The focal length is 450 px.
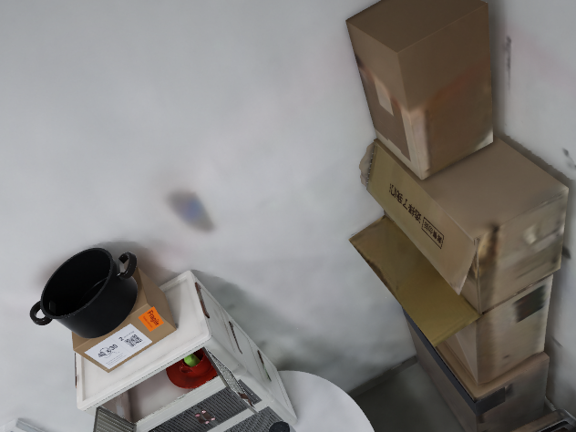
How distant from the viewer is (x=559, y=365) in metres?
1.893

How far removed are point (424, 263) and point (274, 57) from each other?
33.06 inches

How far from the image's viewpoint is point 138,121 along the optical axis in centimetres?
120.5

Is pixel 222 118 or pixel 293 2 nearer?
pixel 293 2

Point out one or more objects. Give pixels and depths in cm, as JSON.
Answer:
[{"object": "white cabinet", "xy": [254, 403], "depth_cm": 168.7}, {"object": "black cooking pot", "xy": [105, 288], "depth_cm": 121.1}, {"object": "open carton", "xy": [516, 226], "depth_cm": 117.4}]

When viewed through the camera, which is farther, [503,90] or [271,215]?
[271,215]

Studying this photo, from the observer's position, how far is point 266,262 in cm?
170.6

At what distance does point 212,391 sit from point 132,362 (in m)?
0.308

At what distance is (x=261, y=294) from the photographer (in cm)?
180.6

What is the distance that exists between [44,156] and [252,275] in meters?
0.843

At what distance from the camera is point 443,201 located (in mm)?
1257

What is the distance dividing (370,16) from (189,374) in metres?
1.304

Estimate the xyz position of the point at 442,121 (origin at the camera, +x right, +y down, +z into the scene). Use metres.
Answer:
(0.409, -0.250, 1.217)

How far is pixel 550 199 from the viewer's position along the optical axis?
115.3 centimetres

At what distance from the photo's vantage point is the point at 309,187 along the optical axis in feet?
5.101

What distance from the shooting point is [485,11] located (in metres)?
1.057

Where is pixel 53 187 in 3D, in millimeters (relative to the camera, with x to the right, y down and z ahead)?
(-652, -79, 1227)

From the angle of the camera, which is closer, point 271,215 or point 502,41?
point 502,41
